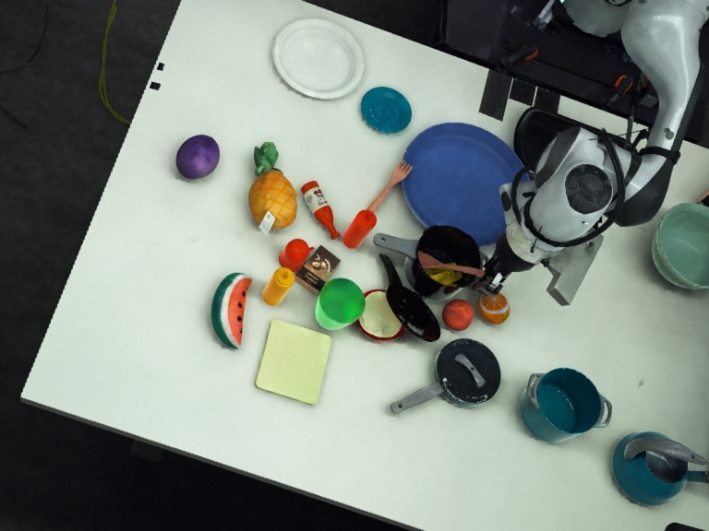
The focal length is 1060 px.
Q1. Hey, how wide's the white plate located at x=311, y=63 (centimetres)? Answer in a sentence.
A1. To fit around the white plate located at x=311, y=63, the fingers should spread 18 cm.

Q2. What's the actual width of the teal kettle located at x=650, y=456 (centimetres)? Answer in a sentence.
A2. The width of the teal kettle located at x=650, y=456 is about 14 cm.

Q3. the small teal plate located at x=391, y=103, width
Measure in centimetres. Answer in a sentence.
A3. The small teal plate located at x=391, y=103 has a width of 10 cm.

